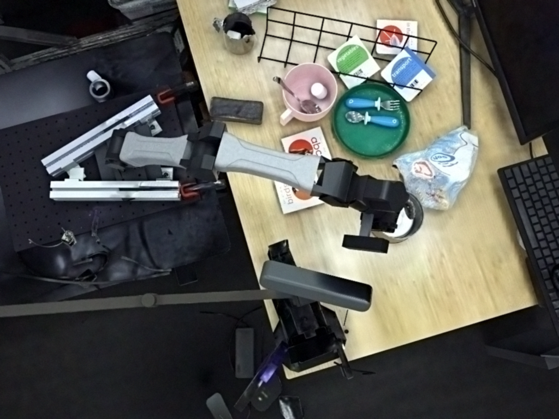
I want to know how far the dark rounded rectangular block at pixel x=220, y=107 is from the camera. Measure in feet.
Answer:
Its depth is about 4.5 ft.
What's the distance from my viewpoint to the silver metal pitcher at pixel x=241, y=47? Measure in feet.
Answer:
Approximately 4.6 ft.
Estimate how far from the lens the black wire rack at pixel x=286, y=10 is. Measure in feet.
Answer:
Depth: 4.4 ft.
depth from camera for the spot at x=536, y=292
Measure in feet.
Answer:
Depth: 4.4 ft.
How far is the spot at x=409, y=19 from where the picture was taken? Measure in feet.
Answer:
Close to 4.8 ft.
In this picture, how far from the camera is the spot at x=126, y=87? Measure in feet.
Answer:
4.8 ft, roughly.
